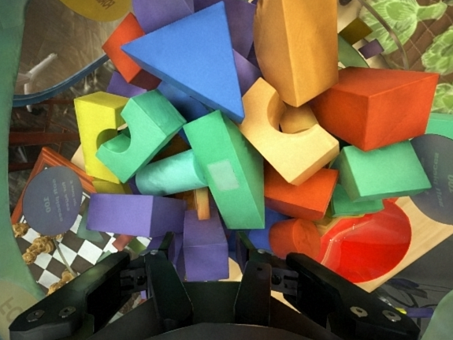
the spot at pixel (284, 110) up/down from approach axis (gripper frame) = 11.0 centimetres up
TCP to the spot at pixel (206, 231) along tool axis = 2.0 centimetres
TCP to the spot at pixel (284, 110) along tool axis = 1.7 centimetres
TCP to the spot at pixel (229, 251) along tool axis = 2.8 centimetres
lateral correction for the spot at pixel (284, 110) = Right
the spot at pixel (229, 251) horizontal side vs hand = Right
